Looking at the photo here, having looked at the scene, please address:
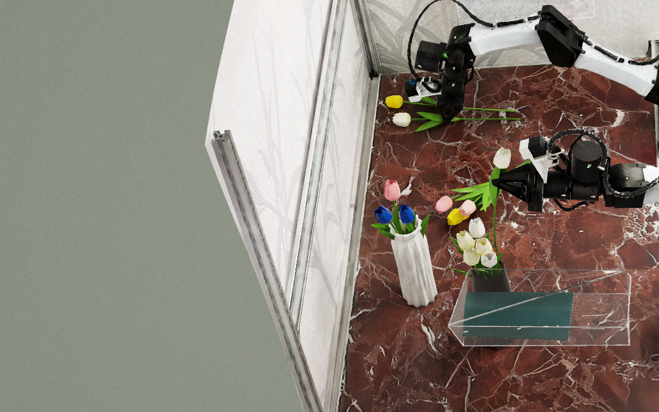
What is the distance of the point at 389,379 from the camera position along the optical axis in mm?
3317

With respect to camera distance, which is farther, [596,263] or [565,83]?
[565,83]

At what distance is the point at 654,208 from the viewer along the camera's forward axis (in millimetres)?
3510

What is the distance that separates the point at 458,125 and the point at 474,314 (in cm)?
96.6

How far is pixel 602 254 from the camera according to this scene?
11.305 feet

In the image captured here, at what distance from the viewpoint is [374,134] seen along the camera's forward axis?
3.852m

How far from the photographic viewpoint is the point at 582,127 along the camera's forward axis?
3.734 m

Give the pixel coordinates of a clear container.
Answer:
(598,292)

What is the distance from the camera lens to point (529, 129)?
148.18 inches

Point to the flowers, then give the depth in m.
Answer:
(446, 204), 3.569 m

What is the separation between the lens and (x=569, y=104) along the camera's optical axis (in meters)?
3.799

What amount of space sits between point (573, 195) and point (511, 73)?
1023 millimetres

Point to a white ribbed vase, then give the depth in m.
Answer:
(407, 251), 3.306 m

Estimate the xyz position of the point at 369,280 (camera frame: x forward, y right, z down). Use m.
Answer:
(3.520, 0.092, 0.175)

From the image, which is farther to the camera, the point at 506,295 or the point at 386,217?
the point at 386,217

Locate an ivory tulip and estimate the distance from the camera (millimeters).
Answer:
[399,118], 3837 millimeters

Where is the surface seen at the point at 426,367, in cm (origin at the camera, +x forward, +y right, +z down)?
(332.1, 21.4, 35.4)

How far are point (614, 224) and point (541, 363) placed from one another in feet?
1.395

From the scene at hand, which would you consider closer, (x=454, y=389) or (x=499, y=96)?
(x=454, y=389)

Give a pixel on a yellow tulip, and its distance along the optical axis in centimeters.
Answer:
(391, 100), 388.9 centimeters

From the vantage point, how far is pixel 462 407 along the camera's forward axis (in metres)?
3.231

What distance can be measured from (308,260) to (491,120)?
0.910 meters
